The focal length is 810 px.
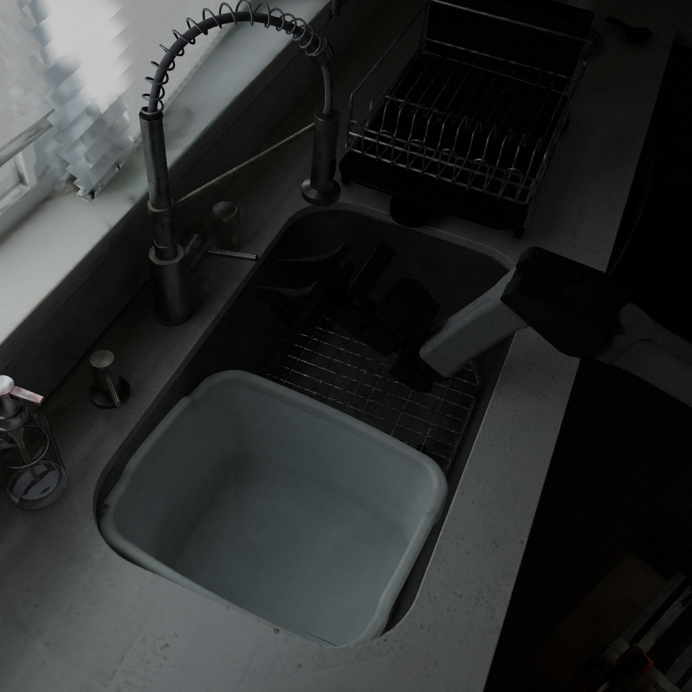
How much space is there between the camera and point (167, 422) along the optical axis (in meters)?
1.058

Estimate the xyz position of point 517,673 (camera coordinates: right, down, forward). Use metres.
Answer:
(0.375, 0.717, 1.768)

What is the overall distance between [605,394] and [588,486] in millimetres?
325

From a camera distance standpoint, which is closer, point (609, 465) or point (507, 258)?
point (507, 258)

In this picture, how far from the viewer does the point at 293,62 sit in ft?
4.719

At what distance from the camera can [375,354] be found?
57.28 inches

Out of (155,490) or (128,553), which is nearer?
(128,553)

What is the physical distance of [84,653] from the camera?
0.836 m

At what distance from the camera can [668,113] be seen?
6.596 ft

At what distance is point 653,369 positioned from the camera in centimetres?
93.6

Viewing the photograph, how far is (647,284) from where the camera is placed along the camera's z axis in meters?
2.386

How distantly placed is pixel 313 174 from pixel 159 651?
1.982ft

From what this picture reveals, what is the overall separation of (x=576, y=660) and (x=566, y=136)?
0.942 meters

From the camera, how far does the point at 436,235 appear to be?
1.328 m

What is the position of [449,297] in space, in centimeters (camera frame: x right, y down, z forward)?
(17.9, -8.4, 140.0)

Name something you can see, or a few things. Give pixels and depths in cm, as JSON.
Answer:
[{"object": "black rack", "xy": [565, 61], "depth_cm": 147.2}, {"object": "metal soap pump", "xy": [103, 378], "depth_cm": 100.8}, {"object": "silver tap", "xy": [180, 263], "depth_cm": 106.5}, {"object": "metal dish rack", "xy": [520, 234], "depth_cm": 130.8}]

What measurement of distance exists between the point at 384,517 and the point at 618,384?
4.496 ft
